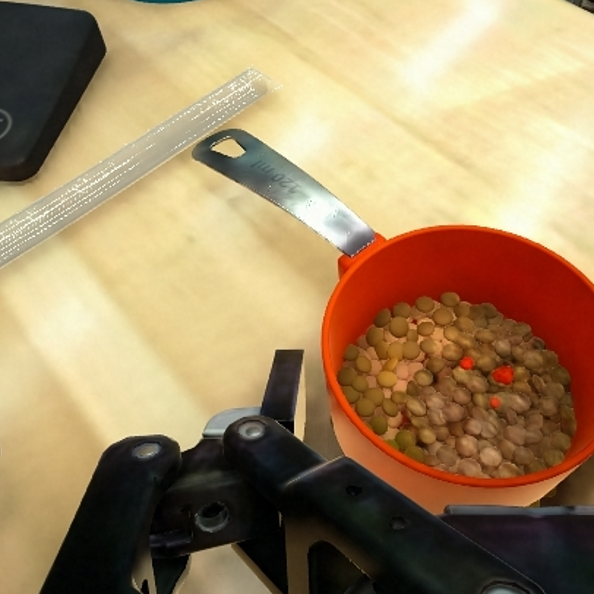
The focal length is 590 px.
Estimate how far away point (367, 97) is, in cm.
25.1
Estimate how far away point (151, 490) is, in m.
0.096
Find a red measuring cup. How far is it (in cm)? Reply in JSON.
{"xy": [376, 278], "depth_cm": 16.5}
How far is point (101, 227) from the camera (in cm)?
21.1
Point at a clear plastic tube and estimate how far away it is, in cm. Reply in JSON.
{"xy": [125, 163], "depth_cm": 21.3}
